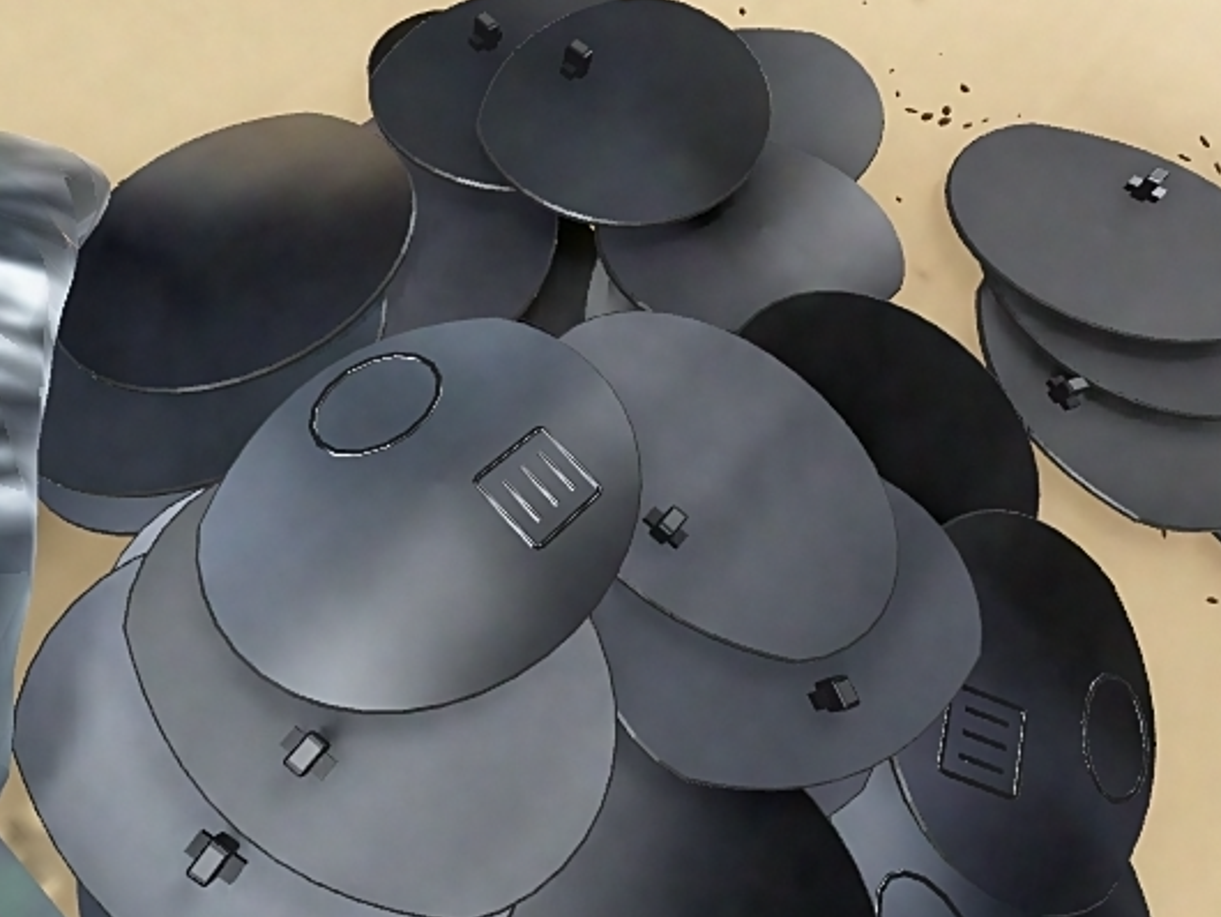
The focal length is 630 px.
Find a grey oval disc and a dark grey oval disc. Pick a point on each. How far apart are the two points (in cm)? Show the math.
Grey oval disc: pixel (496, 533), depth: about 9.2 cm
Dark grey oval disc: pixel (1194, 286), depth: about 13.2 cm
Difference in the image plane: about 15.4 cm
Depth difference = 13.2 - 9.2 = 4.0 cm
Straight-line distance = sqrt(difference in the image plane^2 + depth difference^2) = sqrt(15.4^2 + 4.0^2) = 15.9 cm
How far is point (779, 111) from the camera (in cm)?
15.3
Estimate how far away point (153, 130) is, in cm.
13.5
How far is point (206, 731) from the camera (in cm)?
8.1
